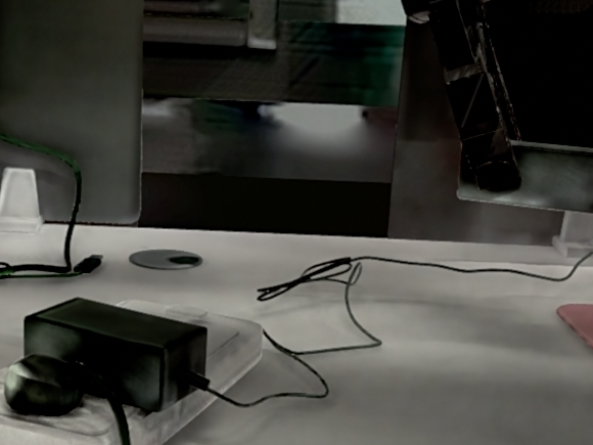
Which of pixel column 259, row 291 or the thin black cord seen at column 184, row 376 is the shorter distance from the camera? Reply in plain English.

Pixel column 259, row 291 and the thin black cord seen at column 184, row 376 differ in depth, and the closer of them is the thin black cord seen at column 184, row 376.

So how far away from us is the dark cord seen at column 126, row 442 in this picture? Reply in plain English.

The range from the camera to the dark cord seen at column 126, row 442 is 19.0 in.

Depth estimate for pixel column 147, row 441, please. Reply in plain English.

The camera is separated from pixel column 147, row 441 by 21.1 in.

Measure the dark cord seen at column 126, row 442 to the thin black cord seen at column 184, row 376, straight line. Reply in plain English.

The dark cord seen at column 126, row 442 and the thin black cord seen at column 184, row 376 are 2.4 in apart.

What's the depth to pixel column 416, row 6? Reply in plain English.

As far as I can tell, pixel column 416, row 6 is 25.5 in from the camera.

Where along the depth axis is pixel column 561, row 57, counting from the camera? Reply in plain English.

The range from the camera to pixel column 561, row 57 is 34.7 in.

